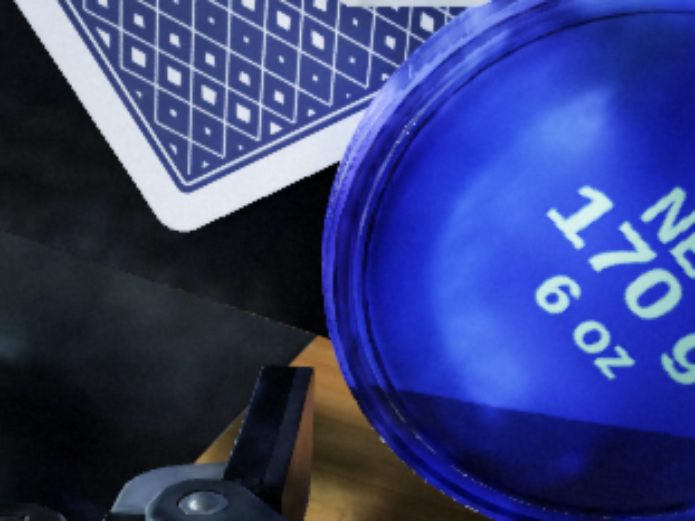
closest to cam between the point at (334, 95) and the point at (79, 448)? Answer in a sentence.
Looking at the point at (334, 95) and the point at (79, 448), the camera sits closer to the point at (334, 95).
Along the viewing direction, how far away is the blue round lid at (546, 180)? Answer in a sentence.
The camera sees the blue round lid at (546, 180) at a depth of 0.137 meters.
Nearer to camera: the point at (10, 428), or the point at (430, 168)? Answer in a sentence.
Of the point at (430, 168) and the point at (10, 428), the one nearer the lens is the point at (430, 168).
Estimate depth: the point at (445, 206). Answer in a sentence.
Along the camera's viewing axis, the point at (445, 206) is 0.140 meters out.
